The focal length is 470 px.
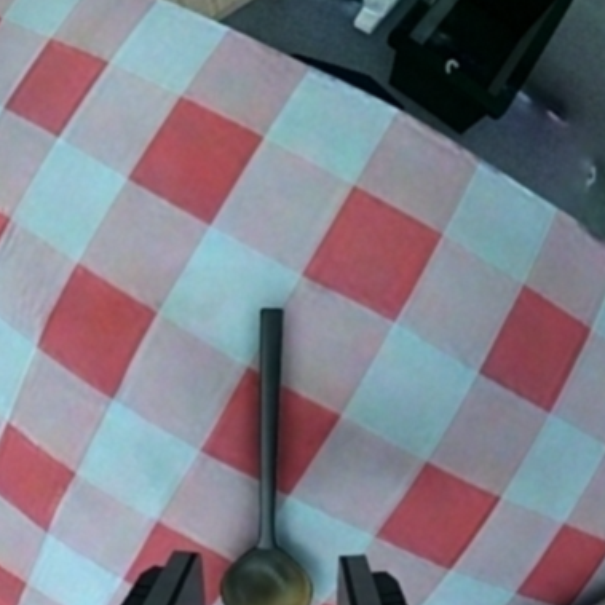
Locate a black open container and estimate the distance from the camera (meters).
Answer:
(481,40), 0.927 meters

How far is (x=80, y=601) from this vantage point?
0.586 ft

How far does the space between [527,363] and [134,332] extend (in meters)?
0.16

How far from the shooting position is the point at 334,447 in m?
0.18

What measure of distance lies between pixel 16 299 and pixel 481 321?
0.632 ft

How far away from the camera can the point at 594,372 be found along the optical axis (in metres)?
0.18

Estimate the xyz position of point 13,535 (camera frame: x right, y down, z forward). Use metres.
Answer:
(-0.136, 0.113, 0.176)

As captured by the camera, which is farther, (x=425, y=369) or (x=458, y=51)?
(x=458, y=51)

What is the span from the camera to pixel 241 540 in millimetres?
178

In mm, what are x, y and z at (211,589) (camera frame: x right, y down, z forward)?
(-40, 127, 179)

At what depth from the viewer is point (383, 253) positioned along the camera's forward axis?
0.18 metres

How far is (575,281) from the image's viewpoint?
0.585 ft

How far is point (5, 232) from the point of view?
175mm

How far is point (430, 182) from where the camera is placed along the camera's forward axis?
0.584 feet

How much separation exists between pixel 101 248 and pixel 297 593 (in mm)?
162

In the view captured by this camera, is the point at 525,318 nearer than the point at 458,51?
Yes

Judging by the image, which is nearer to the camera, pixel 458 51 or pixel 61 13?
pixel 61 13

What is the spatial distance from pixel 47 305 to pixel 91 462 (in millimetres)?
68
